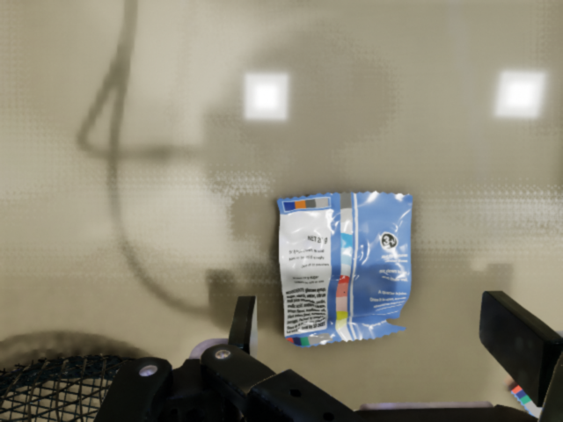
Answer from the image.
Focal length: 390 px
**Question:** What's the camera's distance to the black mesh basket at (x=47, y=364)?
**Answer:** About 19.8 cm

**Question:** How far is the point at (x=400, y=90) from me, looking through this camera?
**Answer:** About 18.9 cm

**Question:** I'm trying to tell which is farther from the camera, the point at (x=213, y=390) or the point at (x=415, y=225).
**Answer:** The point at (x=415, y=225)

